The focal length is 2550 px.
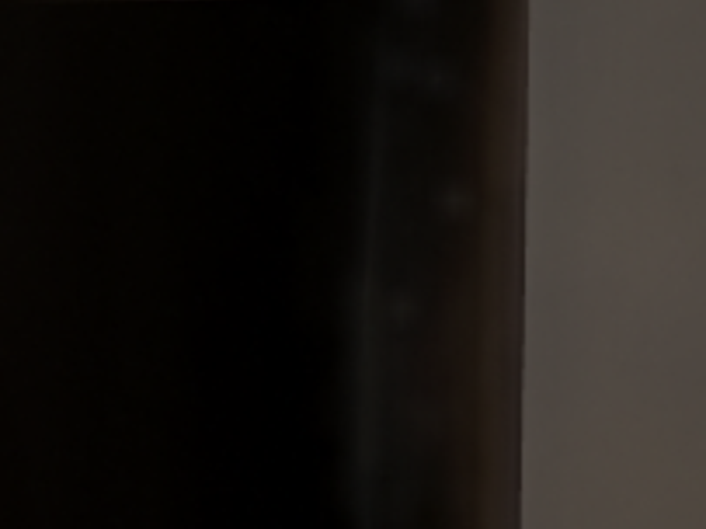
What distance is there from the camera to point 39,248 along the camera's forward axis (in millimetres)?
95

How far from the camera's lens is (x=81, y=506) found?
0.327ft

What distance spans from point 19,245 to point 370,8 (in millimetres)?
16

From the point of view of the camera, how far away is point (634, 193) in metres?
0.141

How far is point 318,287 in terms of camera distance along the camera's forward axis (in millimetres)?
97

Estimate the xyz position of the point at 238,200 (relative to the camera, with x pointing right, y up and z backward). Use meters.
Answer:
(-0.004, 0.002, -0.094)

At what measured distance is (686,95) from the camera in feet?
0.456

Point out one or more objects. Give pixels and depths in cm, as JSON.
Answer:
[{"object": "black cylinder", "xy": [193, 395], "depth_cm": 9.8}]

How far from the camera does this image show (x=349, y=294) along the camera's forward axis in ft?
0.321

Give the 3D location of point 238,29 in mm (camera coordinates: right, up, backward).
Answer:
(-4, 8, -91)

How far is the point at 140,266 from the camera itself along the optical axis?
3.75 inches

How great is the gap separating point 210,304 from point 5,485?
1.2cm

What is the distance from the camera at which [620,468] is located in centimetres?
14.8
